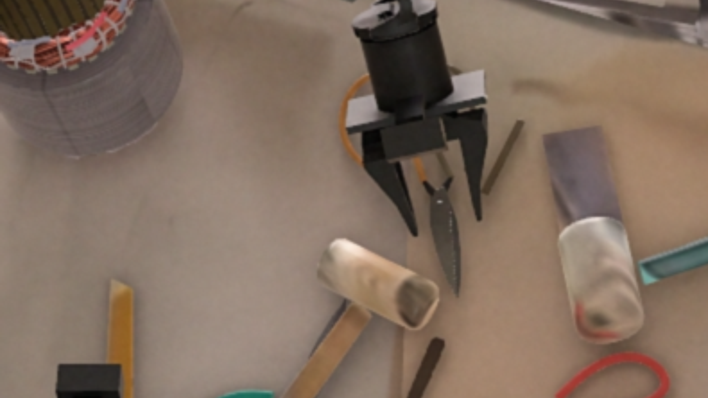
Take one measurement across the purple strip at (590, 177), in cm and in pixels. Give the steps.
Physical size ≈ 4.5 cm
Endpoints: (552, 185), (612, 174)
Size in pixels = √((612 − 552)² + (185 − 174)²) = 61 px
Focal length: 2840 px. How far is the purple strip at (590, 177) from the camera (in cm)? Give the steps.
Distance = focal length × physical size ÷ size in pixels = 2840 × 4.5 ÷ 61 = 209.5 cm
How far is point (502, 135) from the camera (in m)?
2.125
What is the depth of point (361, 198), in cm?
211.6
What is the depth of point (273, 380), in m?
2.061
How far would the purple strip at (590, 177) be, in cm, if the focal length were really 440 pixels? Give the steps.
Distance = focal length × physical size ÷ size in pixels = 440 × 4.5 ÷ 61 = 32.5 cm
